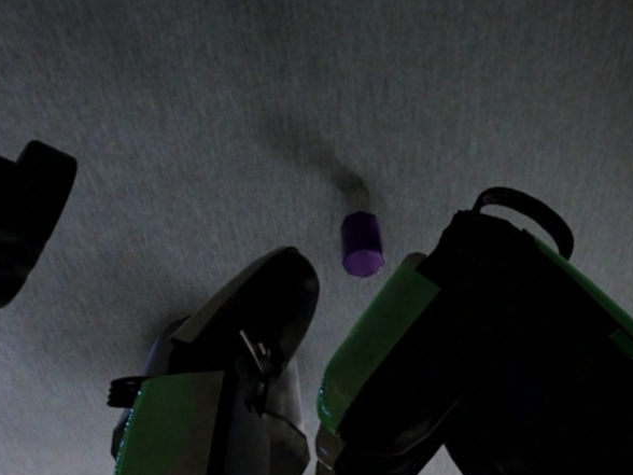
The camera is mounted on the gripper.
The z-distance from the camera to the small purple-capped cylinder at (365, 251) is 20.8 cm.
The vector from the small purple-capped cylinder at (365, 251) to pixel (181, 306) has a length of 13.0 cm.
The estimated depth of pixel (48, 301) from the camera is 29.6 cm.
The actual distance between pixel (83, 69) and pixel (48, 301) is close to 13.7 cm.
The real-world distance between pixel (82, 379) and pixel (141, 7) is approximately 23.2 cm.
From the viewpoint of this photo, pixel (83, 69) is 21.1 cm away.
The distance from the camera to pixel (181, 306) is 29.8 cm.
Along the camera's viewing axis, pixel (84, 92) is 21.7 cm out.
